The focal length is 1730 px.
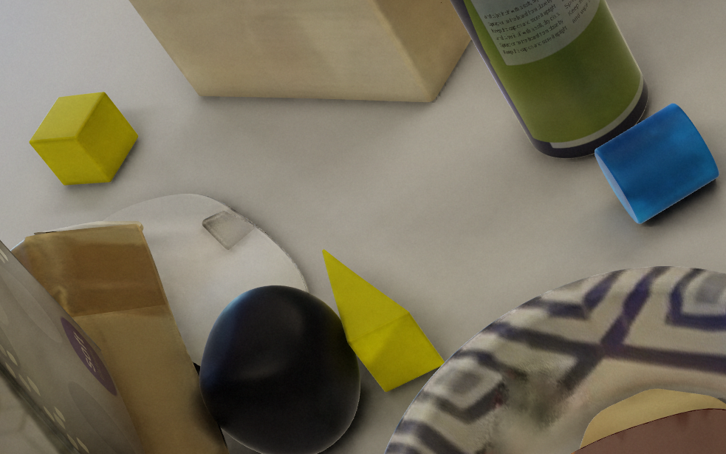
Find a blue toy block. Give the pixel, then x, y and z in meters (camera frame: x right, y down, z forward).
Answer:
(654, 163), at (0.101, -0.022, 0.598)

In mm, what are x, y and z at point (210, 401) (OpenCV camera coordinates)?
(-53, 60, 596)

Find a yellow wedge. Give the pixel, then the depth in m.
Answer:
[372,314], 0.604 m

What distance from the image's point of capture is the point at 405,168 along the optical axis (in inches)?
27.62

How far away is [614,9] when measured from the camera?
709mm

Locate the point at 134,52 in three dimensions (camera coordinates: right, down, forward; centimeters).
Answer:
(-11.4, -8.7, 86.5)

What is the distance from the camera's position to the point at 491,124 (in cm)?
69.5

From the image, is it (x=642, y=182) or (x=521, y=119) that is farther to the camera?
(x=521, y=119)

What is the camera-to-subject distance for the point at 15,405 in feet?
1.577

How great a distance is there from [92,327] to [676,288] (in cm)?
22.7

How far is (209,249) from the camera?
720 millimetres

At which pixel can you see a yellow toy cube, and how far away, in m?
[78, 126], 0.781 m

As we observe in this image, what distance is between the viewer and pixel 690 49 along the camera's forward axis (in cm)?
67.0

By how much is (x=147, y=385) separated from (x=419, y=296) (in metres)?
0.106

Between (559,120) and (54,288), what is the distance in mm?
202

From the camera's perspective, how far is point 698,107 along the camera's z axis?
0.645 m

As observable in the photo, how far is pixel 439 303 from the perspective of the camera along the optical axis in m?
0.638

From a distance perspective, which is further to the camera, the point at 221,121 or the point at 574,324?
the point at 221,121

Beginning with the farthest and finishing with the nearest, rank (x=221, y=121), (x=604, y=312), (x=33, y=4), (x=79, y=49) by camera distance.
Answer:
(x=33, y=4), (x=79, y=49), (x=221, y=121), (x=604, y=312)

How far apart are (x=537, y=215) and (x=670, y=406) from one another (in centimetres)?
12.5
